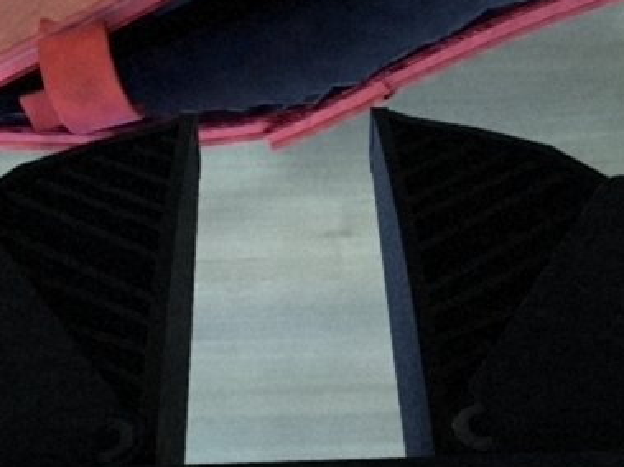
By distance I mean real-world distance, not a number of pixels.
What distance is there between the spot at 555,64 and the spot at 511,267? 21.1 centimetres
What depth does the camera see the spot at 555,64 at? 35.3 centimetres
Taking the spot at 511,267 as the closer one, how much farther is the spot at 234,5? 17.6 centimetres
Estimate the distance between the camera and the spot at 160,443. 13.2 centimetres
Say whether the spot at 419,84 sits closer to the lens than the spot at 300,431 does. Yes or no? yes
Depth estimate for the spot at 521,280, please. 14.9 centimetres
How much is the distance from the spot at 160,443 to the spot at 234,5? 21.6 centimetres
